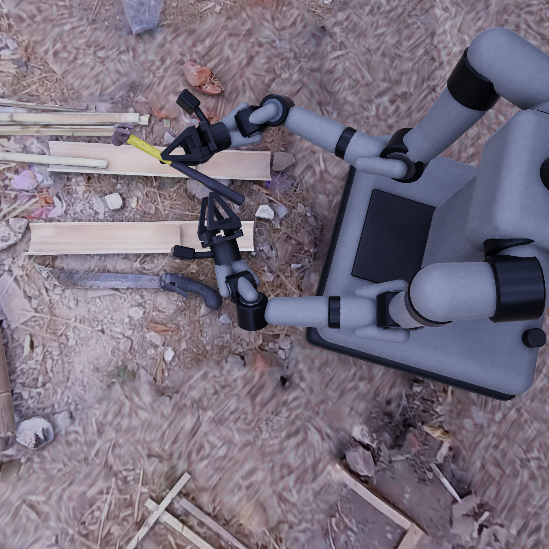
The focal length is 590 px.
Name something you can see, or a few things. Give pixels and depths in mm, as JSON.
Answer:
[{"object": "pale bamboo strip", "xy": [80, 162], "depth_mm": 1393}, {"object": "wooden slat", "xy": [173, 493], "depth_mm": 1259}, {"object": "long narrow strip", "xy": [92, 107], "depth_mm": 1430}, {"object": "hammer", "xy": [124, 134], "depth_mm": 1141}, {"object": "machete", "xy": [80, 277], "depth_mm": 1335}]

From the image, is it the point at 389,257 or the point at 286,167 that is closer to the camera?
the point at 389,257

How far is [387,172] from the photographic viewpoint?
3.623ft

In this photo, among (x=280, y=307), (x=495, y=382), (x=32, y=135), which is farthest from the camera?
(x=32, y=135)

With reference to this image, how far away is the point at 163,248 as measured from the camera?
1368mm

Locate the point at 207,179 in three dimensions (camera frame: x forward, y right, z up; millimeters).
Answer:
(1194, -136, 192)

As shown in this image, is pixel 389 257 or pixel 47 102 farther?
pixel 47 102

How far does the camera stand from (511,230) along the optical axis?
0.800 m

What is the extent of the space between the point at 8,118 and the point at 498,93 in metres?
1.097

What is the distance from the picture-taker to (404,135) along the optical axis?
1100mm

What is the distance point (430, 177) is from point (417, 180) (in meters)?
0.030

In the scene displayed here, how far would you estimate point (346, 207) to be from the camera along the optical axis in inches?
51.00

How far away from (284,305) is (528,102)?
0.540m

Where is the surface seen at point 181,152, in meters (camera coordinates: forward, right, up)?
(1.415, -0.224, 0.294)

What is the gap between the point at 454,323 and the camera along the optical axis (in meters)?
1.221

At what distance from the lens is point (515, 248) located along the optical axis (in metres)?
0.819

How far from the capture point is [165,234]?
4.532 ft

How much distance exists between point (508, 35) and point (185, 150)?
0.638 metres
